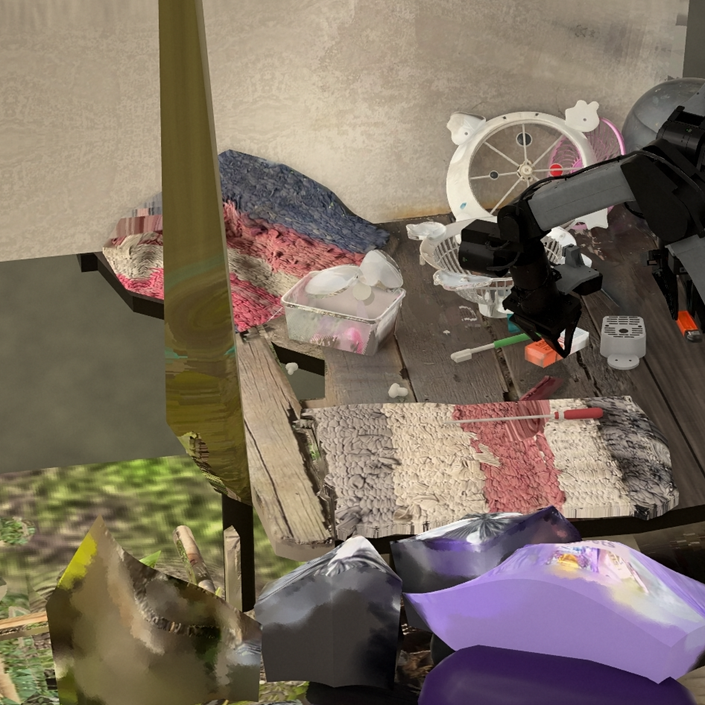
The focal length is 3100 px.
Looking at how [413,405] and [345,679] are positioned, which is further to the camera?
[413,405]

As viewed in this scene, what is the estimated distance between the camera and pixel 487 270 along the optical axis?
438.3cm

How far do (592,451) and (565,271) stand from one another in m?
0.312

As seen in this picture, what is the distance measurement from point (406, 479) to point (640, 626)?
0.583 m

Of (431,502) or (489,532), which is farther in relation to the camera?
(431,502)

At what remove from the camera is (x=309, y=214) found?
488.2cm

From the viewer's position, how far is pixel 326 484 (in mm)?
4191

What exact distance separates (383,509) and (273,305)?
620 millimetres

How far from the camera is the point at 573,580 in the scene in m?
3.760

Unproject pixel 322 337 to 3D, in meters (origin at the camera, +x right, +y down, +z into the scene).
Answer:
(-0.044, -0.022, 4.562)

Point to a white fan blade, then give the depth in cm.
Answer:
(385, 273), 458.3 cm

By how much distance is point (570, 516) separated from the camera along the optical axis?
13.591 ft

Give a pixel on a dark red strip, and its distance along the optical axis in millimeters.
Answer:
[551,383], 4446 millimeters

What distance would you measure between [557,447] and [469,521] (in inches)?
14.70

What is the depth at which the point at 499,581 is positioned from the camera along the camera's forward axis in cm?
377.7

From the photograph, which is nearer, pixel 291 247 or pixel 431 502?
pixel 431 502

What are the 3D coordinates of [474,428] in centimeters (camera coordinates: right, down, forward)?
(17.0, 10.5, 432.0)

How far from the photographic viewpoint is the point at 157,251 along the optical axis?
4.829 metres

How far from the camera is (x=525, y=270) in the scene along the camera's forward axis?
170.96 inches

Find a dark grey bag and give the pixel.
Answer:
[346,587]
